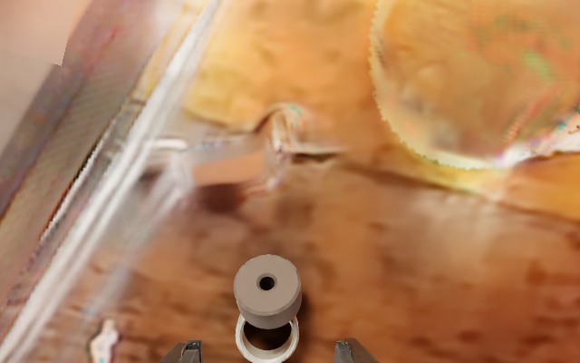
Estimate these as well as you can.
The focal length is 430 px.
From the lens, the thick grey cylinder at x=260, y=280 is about 4.4 in away.
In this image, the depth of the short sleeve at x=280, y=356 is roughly 4.7 in.
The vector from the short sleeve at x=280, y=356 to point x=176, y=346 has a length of 1.5 in.
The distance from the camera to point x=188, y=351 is 3.4 in.
